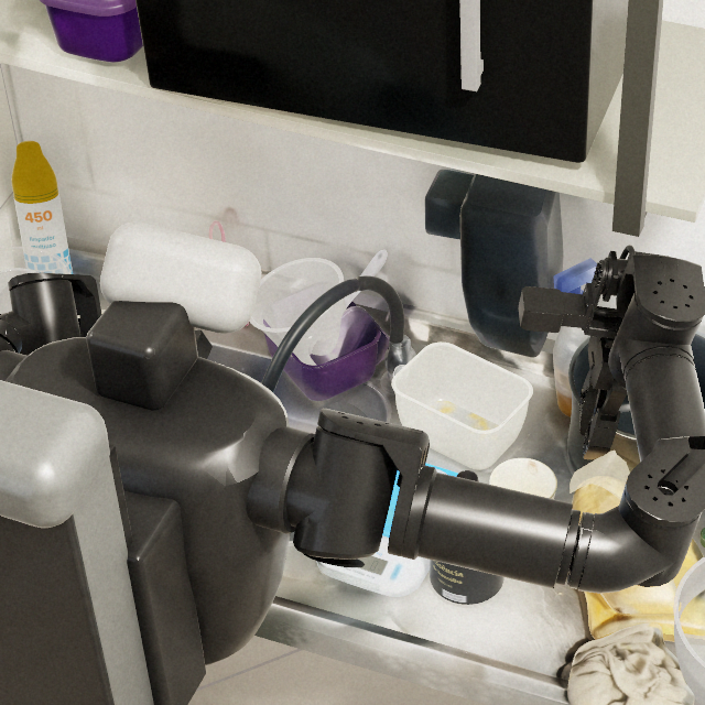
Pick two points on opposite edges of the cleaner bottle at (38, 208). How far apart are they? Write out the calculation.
Real span: about 6.8 cm
Opposite edges: (16, 213), (61, 205)
Span in the image = sqrt((61 - 16)^2 + (213 - 205)^2) = 46 px
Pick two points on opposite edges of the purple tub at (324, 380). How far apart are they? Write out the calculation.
Real span: about 12.7 cm
Opposite edges: (293, 381), (376, 355)
Span in the image = sqrt((376 - 293)^2 + (381 - 355)^2) = 87 px
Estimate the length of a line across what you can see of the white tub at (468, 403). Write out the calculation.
Real span: about 18.6 cm
Opposite edges: (397, 373), (518, 433)
Span in the image = sqrt((518 - 397)^2 + (433 - 373)^2) = 135 px
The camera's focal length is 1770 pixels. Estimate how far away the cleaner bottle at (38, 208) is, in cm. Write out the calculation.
Distance from the camera = focal length * real span / span in the image = 1770 * 6.8 / 46 = 261.7 cm
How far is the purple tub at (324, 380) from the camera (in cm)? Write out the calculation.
Distance from the camera = focal length * real span / span in the image = 1770 * 12.7 / 87 = 258.4 cm
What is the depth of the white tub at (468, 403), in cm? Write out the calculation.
Distance from the camera = focal length * real span / span in the image = 1770 * 18.6 / 135 = 243.9 cm
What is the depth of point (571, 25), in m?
1.774
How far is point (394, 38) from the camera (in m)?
1.862
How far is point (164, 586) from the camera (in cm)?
172.9
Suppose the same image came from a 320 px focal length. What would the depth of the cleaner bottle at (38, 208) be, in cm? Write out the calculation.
Distance from the camera = focal length * real span / span in the image = 320 * 6.8 / 46 = 47.3 cm
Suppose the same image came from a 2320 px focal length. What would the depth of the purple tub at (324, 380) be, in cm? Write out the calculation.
Distance from the camera = focal length * real span / span in the image = 2320 * 12.7 / 87 = 338.7 cm
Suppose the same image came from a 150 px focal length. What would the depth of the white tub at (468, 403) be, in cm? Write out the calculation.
Distance from the camera = focal length * real span / span in the image = 150 * 18.6 / 135 = 20.7 cm
